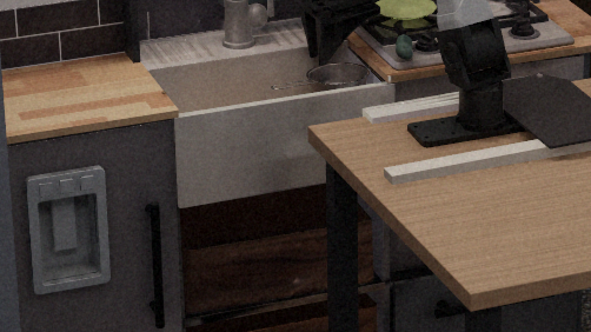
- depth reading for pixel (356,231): 11.4 feet.
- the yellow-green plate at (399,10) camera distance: 12.3 feet.
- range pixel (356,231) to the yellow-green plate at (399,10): 1.5 feet.
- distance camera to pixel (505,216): 10.4 feet.
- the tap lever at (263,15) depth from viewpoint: 12.2 feet.
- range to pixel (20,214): 11.5 feet.
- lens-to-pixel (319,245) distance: 12.1 feet.
